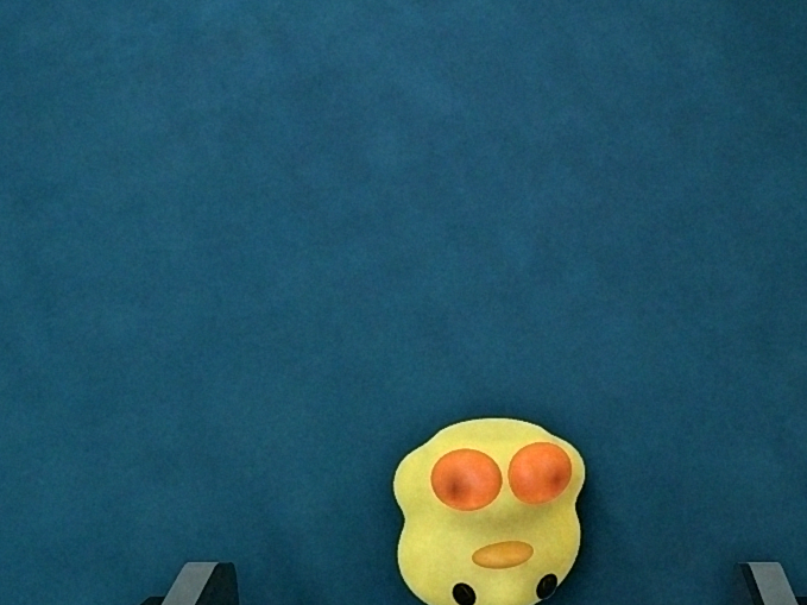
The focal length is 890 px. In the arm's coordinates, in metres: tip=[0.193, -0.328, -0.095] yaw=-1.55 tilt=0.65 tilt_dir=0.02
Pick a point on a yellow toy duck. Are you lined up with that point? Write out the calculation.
Yellow toy duck: pixel (499, 471)
Where the gripper would land, going straight down: (487, 587)
Error right in the picture ≈ 0.002 m
Error up in the picture ≈ 0.019 m
Picture right, in the arm's axes = (cos(yaw), sin(yaw)) = (cos(-1.55), sin(-1.55)) = (0.021, -1.000)
Picture up, in the arm's axes = (-sin(yaw), cos(yaw)) = (1.000, 0.021)
Move = error right * picture right + error up * picture up = 0.002 * (0.021, -1.000) + 0.019 * (1.000, 0.021) = (0.019, -0.002) m
New position = tip + move = (0.193, -0.328) + (0.019, -0.002) = (0.212, -0.330) m
Distance to move = sqrt(0.019^2 + (-0.002)^2) = 0.019 m
Lined up (within 0.02 m)? 0.019 < 0.02, so yes
